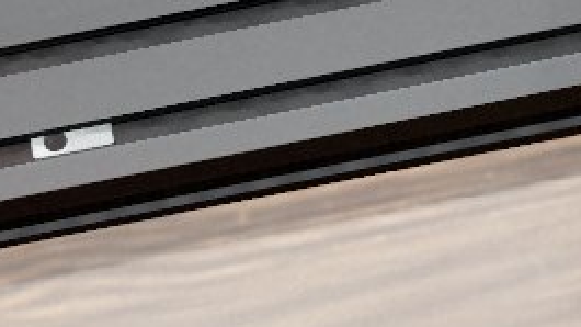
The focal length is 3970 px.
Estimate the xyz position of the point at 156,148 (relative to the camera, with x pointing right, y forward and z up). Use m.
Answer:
(-0.024, 0.717, 0.003)

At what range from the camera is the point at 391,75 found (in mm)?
727

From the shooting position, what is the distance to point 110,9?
0.735 metres

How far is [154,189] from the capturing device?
71.9cm

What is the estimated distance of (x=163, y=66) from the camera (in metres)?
0.726

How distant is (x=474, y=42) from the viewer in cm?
72.2

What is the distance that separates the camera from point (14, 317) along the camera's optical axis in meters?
0.719

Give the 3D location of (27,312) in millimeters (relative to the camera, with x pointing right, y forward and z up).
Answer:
(-47, 719, -27)

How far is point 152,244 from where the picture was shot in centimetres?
72.4

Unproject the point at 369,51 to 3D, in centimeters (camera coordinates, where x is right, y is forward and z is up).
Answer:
(1.4, 72.3, 2.0)

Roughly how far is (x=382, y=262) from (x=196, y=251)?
34 mm

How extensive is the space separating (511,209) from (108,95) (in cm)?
7.6

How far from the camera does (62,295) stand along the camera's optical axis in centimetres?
72.0

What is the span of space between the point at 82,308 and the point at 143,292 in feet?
0.037

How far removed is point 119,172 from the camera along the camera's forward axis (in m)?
0.715

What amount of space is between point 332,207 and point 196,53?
38mm
